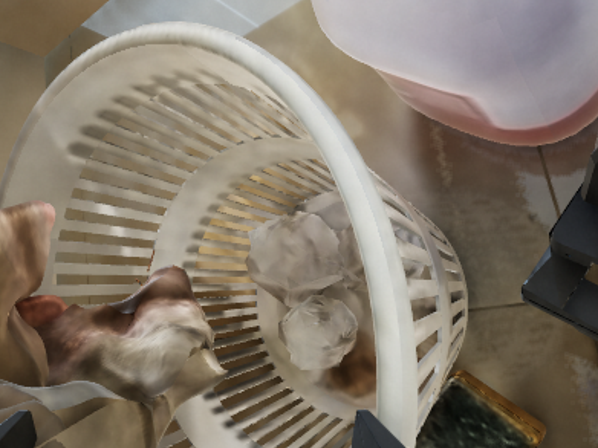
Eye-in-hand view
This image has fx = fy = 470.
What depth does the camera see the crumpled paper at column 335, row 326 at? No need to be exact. 40 cm
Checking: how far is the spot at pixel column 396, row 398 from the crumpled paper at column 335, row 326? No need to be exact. 27 cm
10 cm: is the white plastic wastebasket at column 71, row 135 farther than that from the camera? yes
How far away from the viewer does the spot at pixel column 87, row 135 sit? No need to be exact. 28 cm
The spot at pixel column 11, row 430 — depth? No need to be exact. 10 cm
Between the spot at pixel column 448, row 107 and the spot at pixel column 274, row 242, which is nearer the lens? the spot at pixel column 448, row 107
